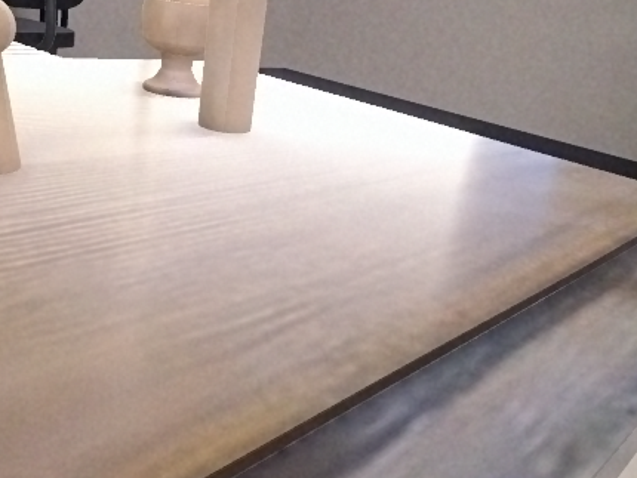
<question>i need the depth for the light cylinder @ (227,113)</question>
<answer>14.2 in</answer>
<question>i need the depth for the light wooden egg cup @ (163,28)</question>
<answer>16.4 in</answer>
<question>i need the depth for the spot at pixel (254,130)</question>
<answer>15.0 in</answer>
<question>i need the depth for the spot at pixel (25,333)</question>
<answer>5.9 in</answer>
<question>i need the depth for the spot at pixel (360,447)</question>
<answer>5.5 in</answer>
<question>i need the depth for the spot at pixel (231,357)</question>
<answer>6.2 in</answer>
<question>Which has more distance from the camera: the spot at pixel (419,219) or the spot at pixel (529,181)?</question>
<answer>the spot at pixel (529,181)</answer>
